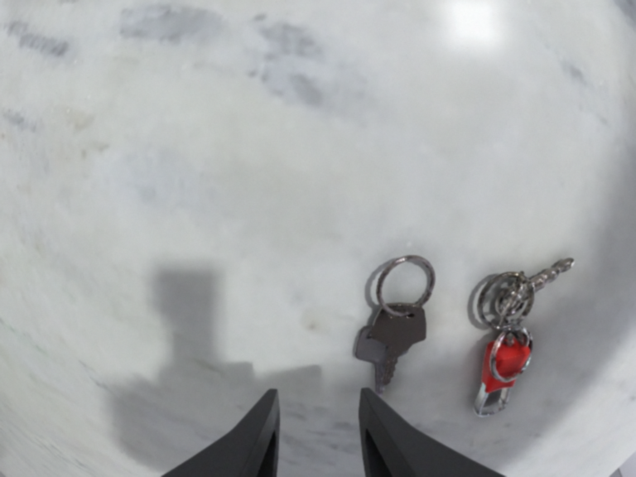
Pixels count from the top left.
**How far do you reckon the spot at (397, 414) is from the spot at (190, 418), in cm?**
14.8 centimetres.

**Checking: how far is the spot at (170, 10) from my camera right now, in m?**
0.096 metres.

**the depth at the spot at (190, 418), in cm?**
15.9 centimetres.

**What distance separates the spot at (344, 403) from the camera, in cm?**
14.6 centimetres.

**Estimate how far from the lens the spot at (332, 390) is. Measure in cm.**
14.4 centimetres.

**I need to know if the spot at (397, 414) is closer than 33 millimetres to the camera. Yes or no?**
No.

